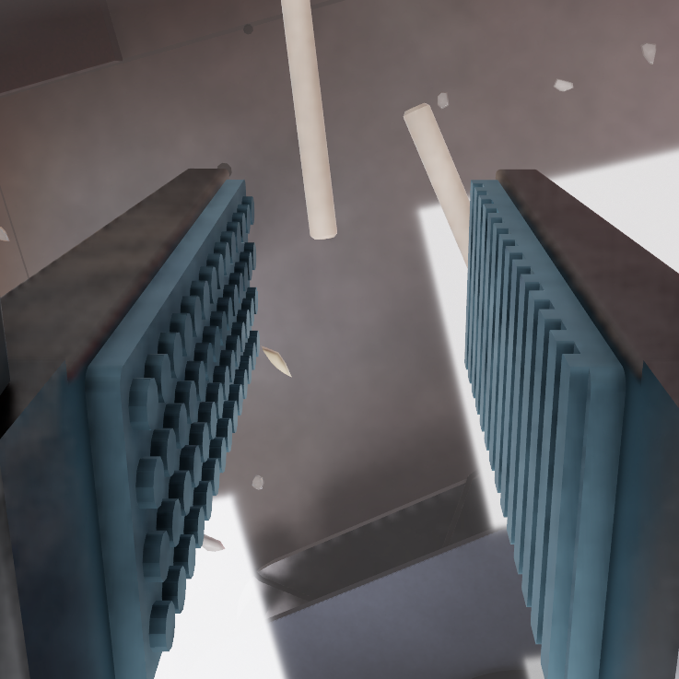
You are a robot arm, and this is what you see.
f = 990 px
Between the short tan stick at 299,16 and the spot at 587,413, the distance is 103 mm.
In this image, the depth of the spot at 621,256 is roughly 74 mm.
The spot at 218,169 sits 111 mm from the camera.
Looking at the short tan stick at 299,16 and the spot at 587,413, the camera sits closer to the spot at 587,413.
Between the spot at 51,275 and the spot at 440,155, the object deeper in the scene is the spot at 440,155.
From the spot at 218,169 to the spot at 660,358 it is 68 mm.
